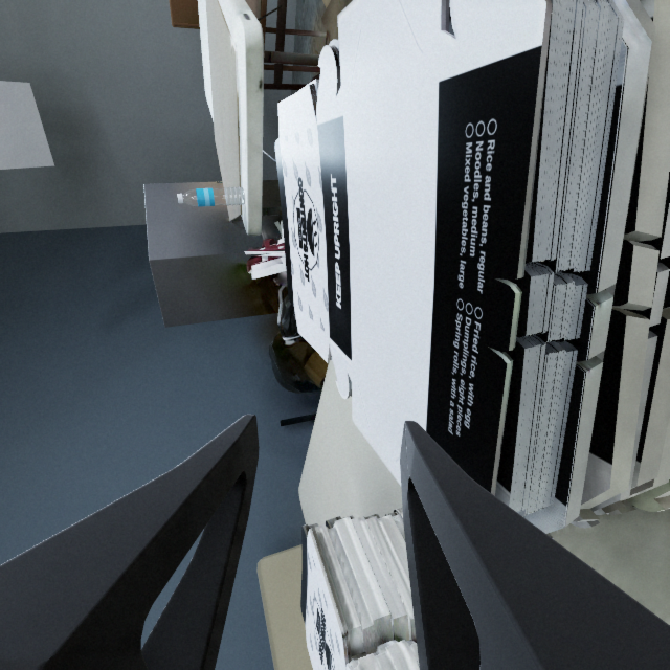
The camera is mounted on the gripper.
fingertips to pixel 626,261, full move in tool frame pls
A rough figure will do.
The hand-frame displacement from the fingertips to pixel 626,261 is 11 centimetres to the right, 3 centimetres up and 7 centimetres forward.

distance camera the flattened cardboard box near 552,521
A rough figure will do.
It's about 19 centimetres away.

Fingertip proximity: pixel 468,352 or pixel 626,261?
That would be pixel 468,352.

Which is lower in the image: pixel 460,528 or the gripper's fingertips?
In the image, pixel 460,528 appears lower than the gripper's fingertips.

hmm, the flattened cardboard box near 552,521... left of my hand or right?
Looks like right.

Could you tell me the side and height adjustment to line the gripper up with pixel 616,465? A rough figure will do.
Slide 12 centimetres to the right and 5 centimetres down.

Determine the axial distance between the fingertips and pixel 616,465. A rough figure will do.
Approximately 4 centimetres.

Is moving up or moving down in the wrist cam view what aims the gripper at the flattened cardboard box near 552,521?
Down.

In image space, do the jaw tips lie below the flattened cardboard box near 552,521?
No.

